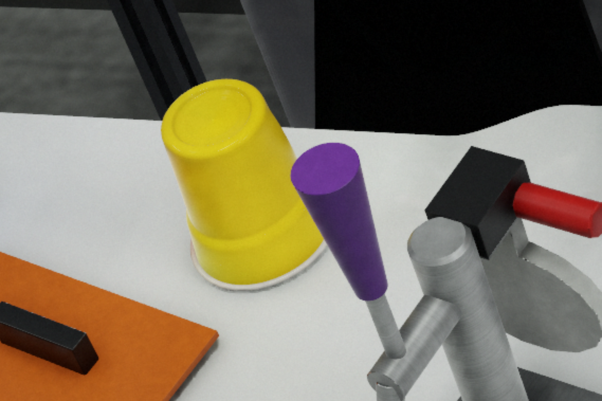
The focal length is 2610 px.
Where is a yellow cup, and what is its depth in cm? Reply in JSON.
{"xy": [242, 201], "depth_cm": 122.2}
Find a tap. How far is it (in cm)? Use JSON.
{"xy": [480, 206], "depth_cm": 102.0}
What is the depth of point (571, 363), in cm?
116.8
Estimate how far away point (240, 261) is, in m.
1.244
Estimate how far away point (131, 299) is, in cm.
126.2
